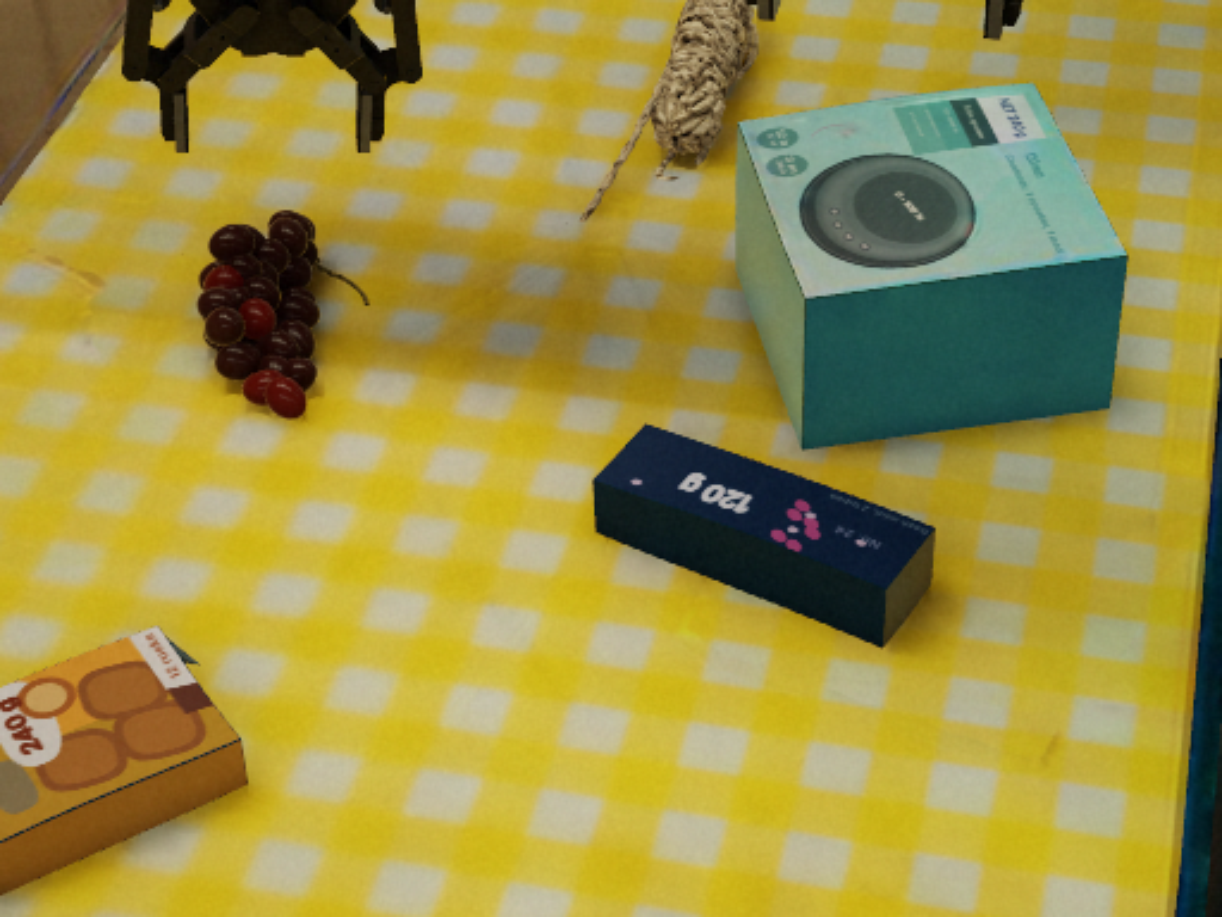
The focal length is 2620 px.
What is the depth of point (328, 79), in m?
1.609
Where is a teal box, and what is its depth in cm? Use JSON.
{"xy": [846, 290], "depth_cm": 126.7}
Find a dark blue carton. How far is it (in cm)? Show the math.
Position in the image: (710, 505)
Endpoints: (605, 465), (924, 594)
Span in the image = √((924 − 605)² + (594 − 465)²) = 344 px
Physical span ≈ 16.5 cm
Distance from the camera = focal length × physical span / span in the image = 2620 × 16.5 / 344 = 125.7 cm
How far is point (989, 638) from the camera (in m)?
1.217
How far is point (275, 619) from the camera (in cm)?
124.0
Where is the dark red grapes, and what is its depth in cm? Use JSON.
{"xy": [251, 318], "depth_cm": 136.9}
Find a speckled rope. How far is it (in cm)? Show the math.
Position in the image: (717, 46)
Endpoints: (647, 103), (715, 136)
Span in the image = √((715 − 647)² + (136 − 103)²) = 76 px
Physical span ≈ 4.5 cm
Distance from the camera = focal length × physical span / span in the image = 2620 × 4.5 / 76 = 155.1 cm
